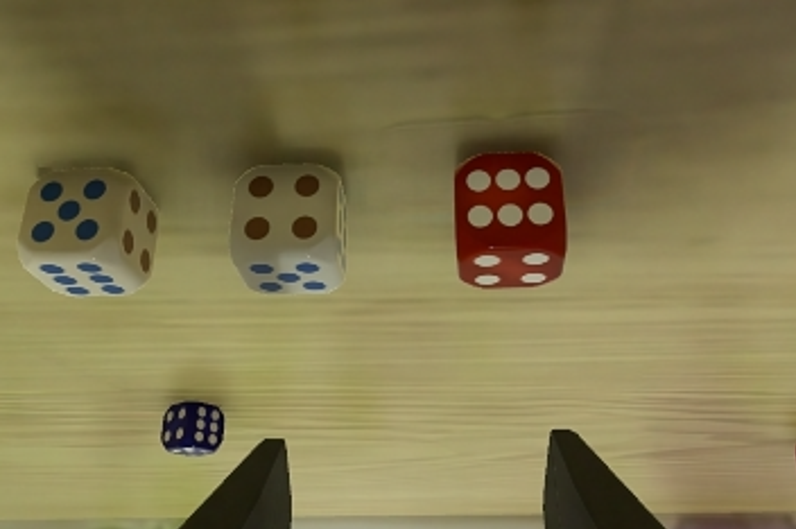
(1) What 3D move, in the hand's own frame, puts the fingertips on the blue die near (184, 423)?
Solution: Left by 61 mm, then down by 66 mm, then forward by 81 mm.
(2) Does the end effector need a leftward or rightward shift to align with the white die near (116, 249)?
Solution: Left.
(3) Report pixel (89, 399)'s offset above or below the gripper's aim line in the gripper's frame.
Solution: Down by 62 mm.
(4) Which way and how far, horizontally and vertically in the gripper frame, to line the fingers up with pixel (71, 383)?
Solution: Left by 86 mm, then down by 50 mm.
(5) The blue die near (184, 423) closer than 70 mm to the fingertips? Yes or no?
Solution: No.
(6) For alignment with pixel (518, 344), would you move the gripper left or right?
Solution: Right.
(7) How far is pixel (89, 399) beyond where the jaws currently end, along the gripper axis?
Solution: 85 mm.
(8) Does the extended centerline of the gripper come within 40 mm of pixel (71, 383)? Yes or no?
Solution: No.
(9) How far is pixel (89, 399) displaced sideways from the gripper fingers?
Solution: Left by 87 mm.
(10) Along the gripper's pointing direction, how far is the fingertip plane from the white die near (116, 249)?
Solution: 9 mm.
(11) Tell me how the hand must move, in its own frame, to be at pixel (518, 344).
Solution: Right by 22 mm, then down by 24 mm, then forward by 62 mm.
